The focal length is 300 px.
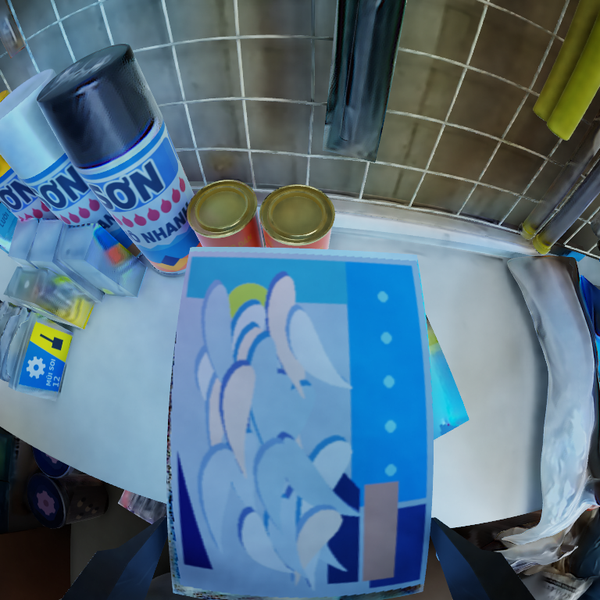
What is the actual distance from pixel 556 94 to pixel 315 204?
18.9cm

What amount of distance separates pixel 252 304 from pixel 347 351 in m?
0.04

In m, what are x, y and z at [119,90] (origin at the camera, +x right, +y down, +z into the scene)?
(-0.093, -0.108, 0.111)

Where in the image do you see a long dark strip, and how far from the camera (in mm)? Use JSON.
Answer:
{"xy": [376, 48], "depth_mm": 121}

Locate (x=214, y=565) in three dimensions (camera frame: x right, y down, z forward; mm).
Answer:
(-31, 96, 77)

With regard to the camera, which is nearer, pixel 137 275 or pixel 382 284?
pixel 382 284

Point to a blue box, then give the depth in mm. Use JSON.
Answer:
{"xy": [302, 401], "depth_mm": 103}

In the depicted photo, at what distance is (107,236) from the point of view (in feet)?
0.71

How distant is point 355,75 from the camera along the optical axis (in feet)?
0.45

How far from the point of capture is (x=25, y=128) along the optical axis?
109 mm

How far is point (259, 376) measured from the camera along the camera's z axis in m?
0.11

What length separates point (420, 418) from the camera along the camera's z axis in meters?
0.10

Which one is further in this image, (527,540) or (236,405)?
(527,540)

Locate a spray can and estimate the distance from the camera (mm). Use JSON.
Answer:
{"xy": [158, 208], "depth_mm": 191}

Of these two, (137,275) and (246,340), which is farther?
(137,275)

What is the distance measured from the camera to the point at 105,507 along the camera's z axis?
1.457 ft

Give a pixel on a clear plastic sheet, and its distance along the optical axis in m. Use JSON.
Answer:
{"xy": [537, 273], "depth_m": 0.253}

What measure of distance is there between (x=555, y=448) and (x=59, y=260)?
1.500 ft

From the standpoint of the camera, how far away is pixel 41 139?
0.406 ft

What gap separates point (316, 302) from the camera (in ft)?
0.38

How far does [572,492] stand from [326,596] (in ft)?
0.80
